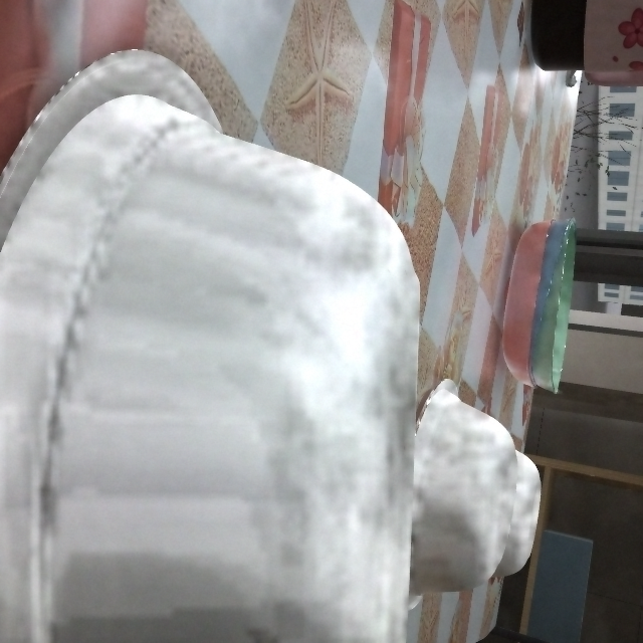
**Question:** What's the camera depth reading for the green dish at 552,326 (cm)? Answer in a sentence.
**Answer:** It's about 54.4 centimeters away.

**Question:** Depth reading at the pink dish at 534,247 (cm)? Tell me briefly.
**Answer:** Roughly 56.7 centimeters from the viewpoint.

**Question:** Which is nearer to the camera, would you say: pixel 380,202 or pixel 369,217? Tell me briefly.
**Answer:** Pixel 369,217, I think.

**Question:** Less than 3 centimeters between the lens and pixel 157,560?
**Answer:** no

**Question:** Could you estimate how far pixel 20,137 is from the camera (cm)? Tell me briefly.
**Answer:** 11.2 centimeters from the camera.

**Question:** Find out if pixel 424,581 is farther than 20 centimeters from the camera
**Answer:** yes

